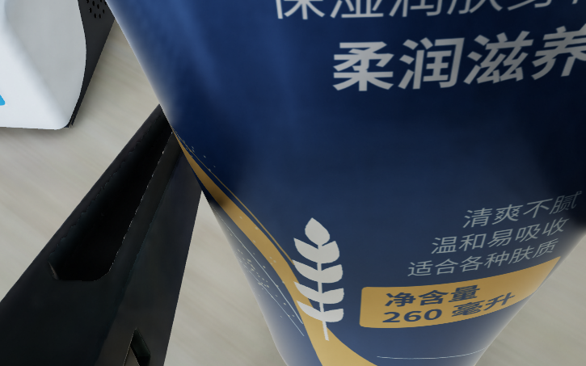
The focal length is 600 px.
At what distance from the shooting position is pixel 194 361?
7.21 inches

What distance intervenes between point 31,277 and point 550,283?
15.7cm

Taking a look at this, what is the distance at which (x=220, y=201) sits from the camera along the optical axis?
93 mm

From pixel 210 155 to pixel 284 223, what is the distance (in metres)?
0.016

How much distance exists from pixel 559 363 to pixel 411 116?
13.3 centimetres

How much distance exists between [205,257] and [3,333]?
5.14 inches

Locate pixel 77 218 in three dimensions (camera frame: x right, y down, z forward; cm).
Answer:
(-3.1, 0.5, 8.7)

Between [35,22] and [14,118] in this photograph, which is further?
[14,118]

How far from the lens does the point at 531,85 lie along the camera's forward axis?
6.8 cm

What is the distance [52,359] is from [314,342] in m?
0.063

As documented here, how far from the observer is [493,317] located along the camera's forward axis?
113 millimetres

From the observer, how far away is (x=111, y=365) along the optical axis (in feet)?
0.241

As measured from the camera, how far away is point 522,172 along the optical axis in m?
0.080

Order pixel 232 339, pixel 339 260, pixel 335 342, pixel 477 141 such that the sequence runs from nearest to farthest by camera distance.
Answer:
1. pixel 477 141
2. pixel 339 260
3. pixel 335 342
4. pixel 232 339

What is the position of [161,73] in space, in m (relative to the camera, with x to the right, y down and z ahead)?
(-0.016, -0.013, 0.073)

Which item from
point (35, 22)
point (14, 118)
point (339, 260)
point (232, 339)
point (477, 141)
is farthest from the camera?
point (14, 118)

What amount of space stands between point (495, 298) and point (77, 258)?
0.231ft

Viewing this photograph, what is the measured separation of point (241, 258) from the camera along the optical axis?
0.353 ft

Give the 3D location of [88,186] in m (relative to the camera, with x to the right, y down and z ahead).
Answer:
(-0.075, 0.001, 0.222)

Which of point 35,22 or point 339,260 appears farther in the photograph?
point 35,22

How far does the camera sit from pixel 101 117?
0.783ft

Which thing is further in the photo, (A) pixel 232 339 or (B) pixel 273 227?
(A) pixel 232 339

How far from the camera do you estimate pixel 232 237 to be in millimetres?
102
